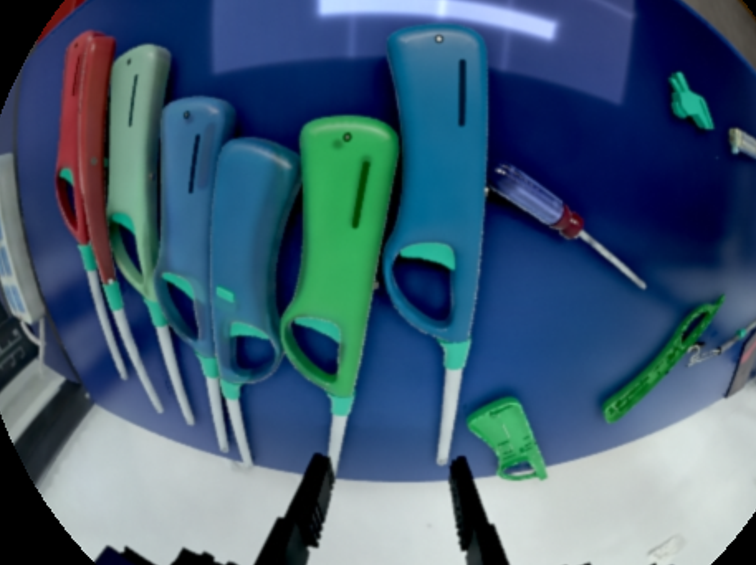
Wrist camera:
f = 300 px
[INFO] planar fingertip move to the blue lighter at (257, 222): 54 millimeters to the left / 99 millimeters up.
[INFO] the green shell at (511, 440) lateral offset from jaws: 90 millimeters to the right.
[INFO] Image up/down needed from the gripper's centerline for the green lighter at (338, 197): Up.
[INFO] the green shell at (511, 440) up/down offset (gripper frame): 64 millimeters down.
